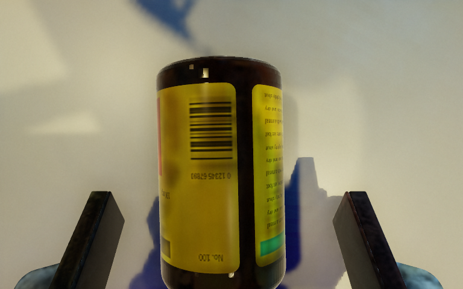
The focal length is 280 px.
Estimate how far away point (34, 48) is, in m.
0.139
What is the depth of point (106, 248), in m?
0.099
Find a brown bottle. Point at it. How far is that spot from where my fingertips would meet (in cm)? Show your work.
Where the fingertips would meet: at (229, 178), depth ~ 12.0 cm
Brown bottle: at (217, 152), depth ~ 8.9 cm
Ahead = object depth - fingertip depth = 8.9 - 12.0 = -3.1 cm
Right of the fingertips ~ -0.3 cm
Down from the fingertips ~ -1.2 cm
Total distance = sqrt(ahead**2 + right**2 + down**2) = sqrt((-3.1)**2 + (-0.3)**2 + (-1.2)**2) = 3.3 cm
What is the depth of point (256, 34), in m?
0.138
